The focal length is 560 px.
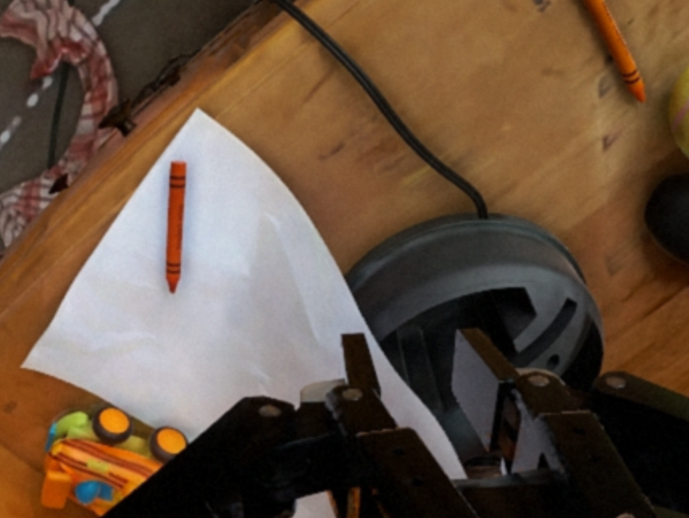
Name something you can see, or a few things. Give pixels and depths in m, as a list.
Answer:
- orange crayon (628,78): 0.260 m
- black computer mouse (686,202): 0.286 m
- power cord (438,165): 0.271 m
- red crayon (173,231): 0.283 m

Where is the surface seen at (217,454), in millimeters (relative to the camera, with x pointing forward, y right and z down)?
(96, -23, 36)

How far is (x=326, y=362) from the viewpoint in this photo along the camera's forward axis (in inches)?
11.23

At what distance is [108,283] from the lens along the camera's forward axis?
12.00 inches

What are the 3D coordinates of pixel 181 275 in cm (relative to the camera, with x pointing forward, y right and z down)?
(30.8, -9.2, 1.0)

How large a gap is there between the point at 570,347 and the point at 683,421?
17.0cm

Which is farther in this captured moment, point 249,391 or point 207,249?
point 249,391

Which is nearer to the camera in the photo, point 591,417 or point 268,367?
point 591,417

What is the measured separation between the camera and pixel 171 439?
365mm

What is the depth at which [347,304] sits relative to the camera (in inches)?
10.33

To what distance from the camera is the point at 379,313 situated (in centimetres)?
27.3

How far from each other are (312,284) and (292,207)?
0.040m

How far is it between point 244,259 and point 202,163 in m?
0.057

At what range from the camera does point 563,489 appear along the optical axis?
0.274 ft

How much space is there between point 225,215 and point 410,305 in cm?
10.7

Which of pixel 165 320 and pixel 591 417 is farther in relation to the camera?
pixel 165 320

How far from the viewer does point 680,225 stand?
11.44 inches

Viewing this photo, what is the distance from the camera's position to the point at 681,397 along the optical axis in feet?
0.360
